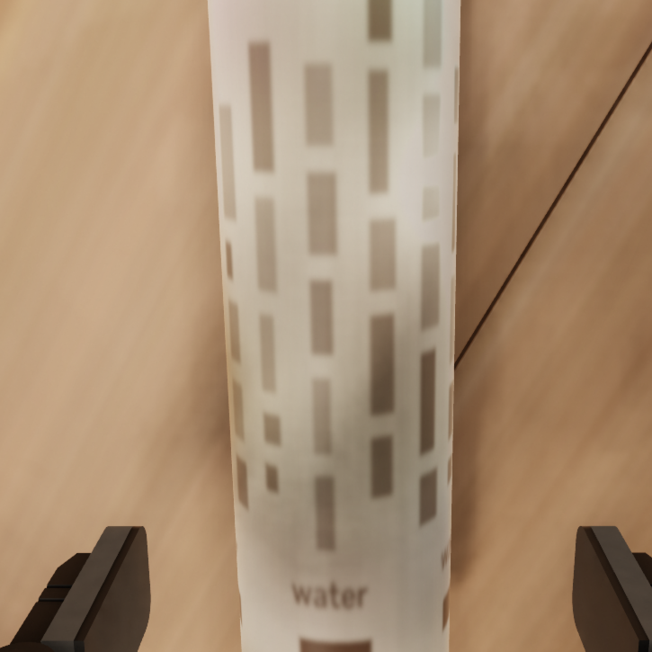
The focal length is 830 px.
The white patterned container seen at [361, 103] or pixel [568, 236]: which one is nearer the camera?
The white patterned container seen at [361, 103]
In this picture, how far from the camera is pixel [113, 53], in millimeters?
Approx. 189 mm
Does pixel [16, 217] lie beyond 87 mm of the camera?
Yes
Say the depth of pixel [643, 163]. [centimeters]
Approx. 19.1 cm
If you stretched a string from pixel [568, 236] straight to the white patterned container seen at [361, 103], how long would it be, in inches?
Approx. 3.0 in
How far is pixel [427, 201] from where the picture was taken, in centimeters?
Approx. 15.3 cm
